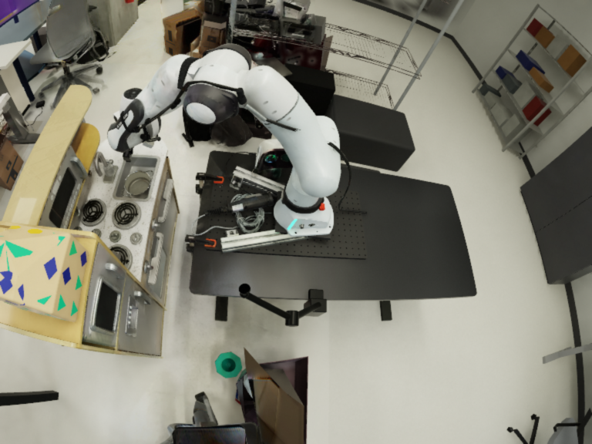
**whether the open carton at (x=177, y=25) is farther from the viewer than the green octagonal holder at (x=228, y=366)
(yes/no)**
Yes

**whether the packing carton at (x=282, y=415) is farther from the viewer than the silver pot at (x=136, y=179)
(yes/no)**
No

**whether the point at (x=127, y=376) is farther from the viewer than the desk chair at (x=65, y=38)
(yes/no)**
No

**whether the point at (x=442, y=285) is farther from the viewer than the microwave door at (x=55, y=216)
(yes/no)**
Yes

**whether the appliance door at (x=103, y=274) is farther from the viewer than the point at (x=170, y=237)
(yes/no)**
No

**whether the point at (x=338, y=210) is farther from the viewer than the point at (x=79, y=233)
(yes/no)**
Yes

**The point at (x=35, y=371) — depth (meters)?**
Approx. 1.09 metres

